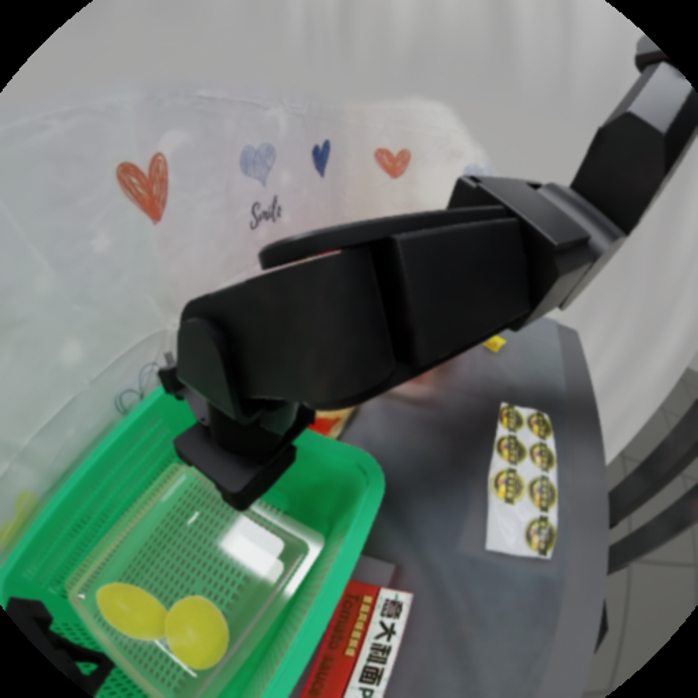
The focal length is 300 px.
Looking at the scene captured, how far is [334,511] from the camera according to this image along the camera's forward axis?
10.38 inches

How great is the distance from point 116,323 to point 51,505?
20.0cm

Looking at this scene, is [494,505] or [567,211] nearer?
[567,211]

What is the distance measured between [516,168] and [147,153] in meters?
0.663

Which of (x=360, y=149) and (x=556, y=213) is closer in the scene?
(x=556, y=213)

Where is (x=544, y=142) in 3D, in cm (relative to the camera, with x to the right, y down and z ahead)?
(41.5, -43.8, 42.8)

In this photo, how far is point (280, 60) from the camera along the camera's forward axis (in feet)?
0.982

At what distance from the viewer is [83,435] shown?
0.227m

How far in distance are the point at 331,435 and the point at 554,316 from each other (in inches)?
25.04

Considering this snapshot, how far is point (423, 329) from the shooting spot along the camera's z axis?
5.17 inches

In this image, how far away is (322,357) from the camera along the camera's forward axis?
0.117 metres

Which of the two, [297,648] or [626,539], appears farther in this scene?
[626,539]

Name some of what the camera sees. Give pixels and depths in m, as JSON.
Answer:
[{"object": "sticker sheet", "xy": [525, 438], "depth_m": 0.360}, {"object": "clear plastic box", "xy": [192, 550], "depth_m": 0.167}]

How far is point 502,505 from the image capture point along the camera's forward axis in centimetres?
28.4

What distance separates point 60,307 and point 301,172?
1.469ft

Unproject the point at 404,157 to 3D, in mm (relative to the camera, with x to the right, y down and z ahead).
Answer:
(123, -428, 564)

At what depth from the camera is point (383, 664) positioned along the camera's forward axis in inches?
5.61

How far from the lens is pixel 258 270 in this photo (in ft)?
1.489
